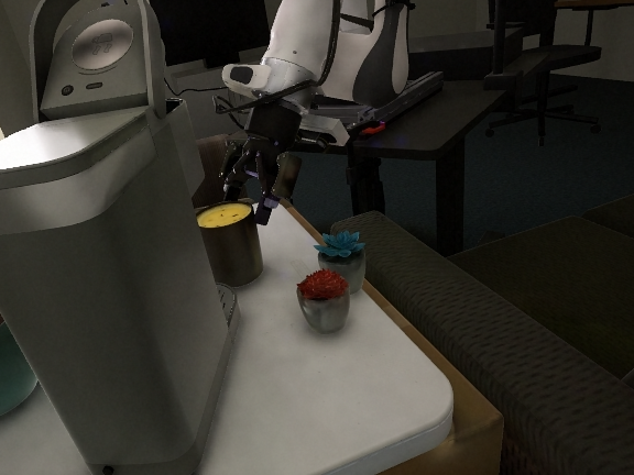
How far does the camera sit from pixel (316, 313)?
(a) 86.4 cm
(b) 51.7 cm
(c) 31.0 cm
=> (b) 51.7 cm
Need depth of the grey machine at (83, 294) from the camera.
(a) 42.9 cm
(b) 29.6 cm
=> (b) 29.6 cm
Along the viewing direction, how far away is pixel (363, 304)?
(a) 58.4 cm
(b) 30.9 cm
=> (a) 58.4 cm
Can you measure pixel (14, 400) to the red succulent at (331, 302)?
(a) 79.5 cm
(b) 36.5 cm
=> (b) 36.5 cm
am i right that the red succulent at (331, 302) is further from camera than pixel (170, 463)
(a) No
(b) Yes
=> (b) Yes
Could you estimate how far pixel (417, 43) is from the camera?
(a) 162.1 cm
(b) 263.7 cm
=> (a) 162.1 cm
between pixel (350, 11) and pixel (14, 400) which is further from camera
(a) pixel (14, 400)
(b) pixel (350, 11)
=> (b) pixel (350, 11)
What's the z-distance of pixel (173, 167) from the camera?
(a) 59.6 cm
(b) 87.0 cm
(c) 127.0 cm
(d) 40.9 cm
=> (d) 40.9 cm
